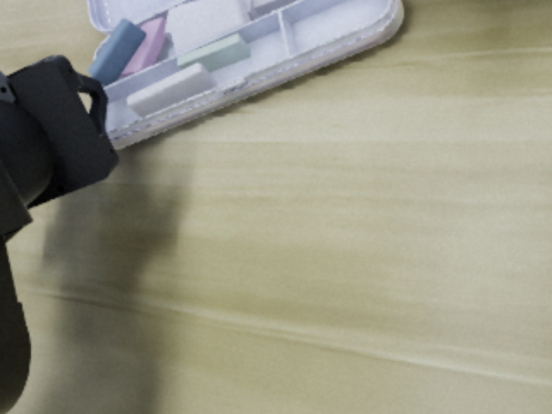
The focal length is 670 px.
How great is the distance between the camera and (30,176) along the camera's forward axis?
0.992 feet

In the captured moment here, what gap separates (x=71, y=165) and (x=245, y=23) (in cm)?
13.8

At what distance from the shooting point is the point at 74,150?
321 mm

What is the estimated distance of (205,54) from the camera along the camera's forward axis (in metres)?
0.39

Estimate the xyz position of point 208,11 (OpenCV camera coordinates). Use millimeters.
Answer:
(-41, -121, 397)

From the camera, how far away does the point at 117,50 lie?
0.41 meters

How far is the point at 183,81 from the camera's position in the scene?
0.38 metres

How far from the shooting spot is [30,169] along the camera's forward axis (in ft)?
0.99

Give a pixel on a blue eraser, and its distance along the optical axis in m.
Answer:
[121, 43], 0.413 m

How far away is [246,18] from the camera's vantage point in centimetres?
39.1

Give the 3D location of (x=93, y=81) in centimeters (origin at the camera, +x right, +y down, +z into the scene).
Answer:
(-11.3, -7.8, 39.9)

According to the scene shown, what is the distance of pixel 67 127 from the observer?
316mm

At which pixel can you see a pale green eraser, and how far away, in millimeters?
[219, 55], 390 millimeters

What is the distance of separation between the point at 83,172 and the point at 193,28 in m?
0.13

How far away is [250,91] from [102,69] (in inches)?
4.19
